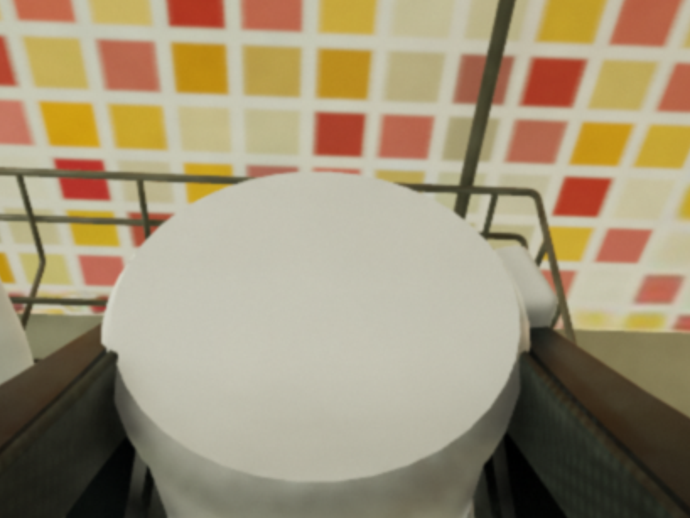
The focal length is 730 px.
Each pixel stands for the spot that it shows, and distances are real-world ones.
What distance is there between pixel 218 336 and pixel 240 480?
0.051ft

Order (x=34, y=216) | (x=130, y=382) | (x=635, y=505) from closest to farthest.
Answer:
(x=635, y=505) → (x=130, y=382) → (x=34, y=216)

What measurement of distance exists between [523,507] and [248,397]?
0.03 m

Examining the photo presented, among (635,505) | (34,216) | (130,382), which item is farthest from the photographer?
(34,216)

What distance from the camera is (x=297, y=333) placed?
0.238 feet

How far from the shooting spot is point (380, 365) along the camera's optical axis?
0.07 m

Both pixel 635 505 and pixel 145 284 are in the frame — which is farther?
pixel 145 284

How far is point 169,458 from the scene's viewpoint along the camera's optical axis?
0.06 metres

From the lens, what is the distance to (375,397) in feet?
0.22

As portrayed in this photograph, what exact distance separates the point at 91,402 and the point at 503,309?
0.04 m

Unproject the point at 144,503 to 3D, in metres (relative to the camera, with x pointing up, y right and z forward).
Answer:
(-0.027, -0.022, 0.078)

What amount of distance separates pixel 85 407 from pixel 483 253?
44mm

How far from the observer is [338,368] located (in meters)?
0.07

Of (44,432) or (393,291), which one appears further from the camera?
(393,291)

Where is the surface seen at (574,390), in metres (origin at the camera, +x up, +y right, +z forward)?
(-0.011, 0.020, 0.063)

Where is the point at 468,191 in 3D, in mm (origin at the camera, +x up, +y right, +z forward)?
(25, 46, 277)

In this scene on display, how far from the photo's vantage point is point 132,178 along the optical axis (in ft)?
0.89

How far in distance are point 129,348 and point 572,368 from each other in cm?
4.2

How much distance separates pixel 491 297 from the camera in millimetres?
77

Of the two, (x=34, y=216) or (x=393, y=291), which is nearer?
(x=393, y=291)

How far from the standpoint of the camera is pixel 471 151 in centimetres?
26.9

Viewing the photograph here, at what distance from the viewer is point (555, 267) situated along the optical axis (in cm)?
25.5

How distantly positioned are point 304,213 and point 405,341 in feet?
0.07
